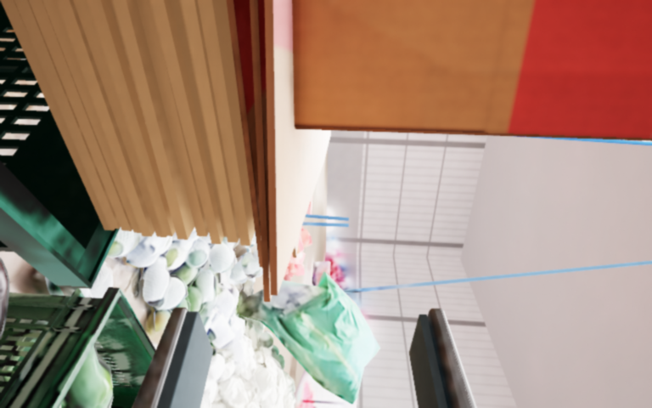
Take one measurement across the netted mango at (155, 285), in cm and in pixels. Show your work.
Physical span ≈ 14.7 cm
Opposite edges: (151, 305), (160, 270)
Apparent span = √((160 - 151)² + (305 - 270)²) = 36 px
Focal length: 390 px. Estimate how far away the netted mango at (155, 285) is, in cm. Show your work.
Distance from the camera = focal length × physical span / apparent span = 390 × 14.7 / 36 = 159.2 cm
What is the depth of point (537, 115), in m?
0.19
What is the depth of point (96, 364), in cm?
92.9
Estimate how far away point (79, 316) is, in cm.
80.1
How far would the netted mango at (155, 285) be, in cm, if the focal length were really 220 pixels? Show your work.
Distance from the camera = focal length × physical span / apparent span = 220 × 14.7 / 36 = 89.8 cm
